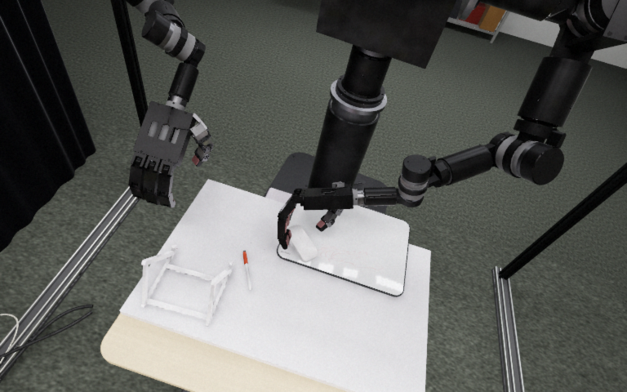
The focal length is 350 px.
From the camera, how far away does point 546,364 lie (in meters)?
1.718

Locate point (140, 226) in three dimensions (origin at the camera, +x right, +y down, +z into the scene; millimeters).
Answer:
(-884, 157, 1816)

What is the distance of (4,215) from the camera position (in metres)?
1.586

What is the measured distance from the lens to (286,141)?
2.441 m

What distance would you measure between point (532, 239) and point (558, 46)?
5.730 feet

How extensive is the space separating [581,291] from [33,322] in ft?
8.990

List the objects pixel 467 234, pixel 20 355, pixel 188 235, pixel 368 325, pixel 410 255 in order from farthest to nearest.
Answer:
pixel 467 234, pixel 20 355, pixel 410 255, pixel 188 235, pixel 368 325

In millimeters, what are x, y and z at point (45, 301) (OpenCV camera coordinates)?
(-1109, 437, 1467)

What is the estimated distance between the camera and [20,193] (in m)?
1.632

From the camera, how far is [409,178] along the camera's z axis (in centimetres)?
87.6

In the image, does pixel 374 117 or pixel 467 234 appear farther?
pixel 467 234

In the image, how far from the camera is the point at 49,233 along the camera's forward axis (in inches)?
67.18

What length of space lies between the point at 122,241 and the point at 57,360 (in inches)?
22.02

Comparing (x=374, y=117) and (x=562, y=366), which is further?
(x=562, y=366)

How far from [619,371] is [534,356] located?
1.475 ft

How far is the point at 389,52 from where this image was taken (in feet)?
2.896

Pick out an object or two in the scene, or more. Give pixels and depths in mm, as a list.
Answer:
- white whiteboard eraser (300, 240): 1072 mm
- white stand (170, 307): 902 mm

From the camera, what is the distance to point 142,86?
5.493 feet
